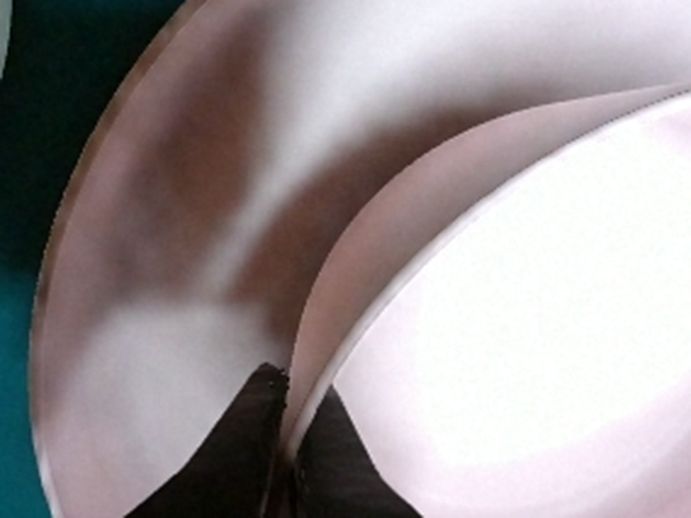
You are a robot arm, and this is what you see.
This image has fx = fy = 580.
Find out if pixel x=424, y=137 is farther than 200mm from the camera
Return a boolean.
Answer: False
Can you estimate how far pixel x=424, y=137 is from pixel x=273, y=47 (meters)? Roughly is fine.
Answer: Roughly 0.03m in a straight line.
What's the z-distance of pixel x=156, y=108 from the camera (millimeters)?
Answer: 87mm, roughly.
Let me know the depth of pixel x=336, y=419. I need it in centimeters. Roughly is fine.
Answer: The camera is 8cm from pixel x=336, y=419.
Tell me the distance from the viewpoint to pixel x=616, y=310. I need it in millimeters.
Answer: Close to 129mm.
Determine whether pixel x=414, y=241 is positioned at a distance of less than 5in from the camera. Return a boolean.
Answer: True
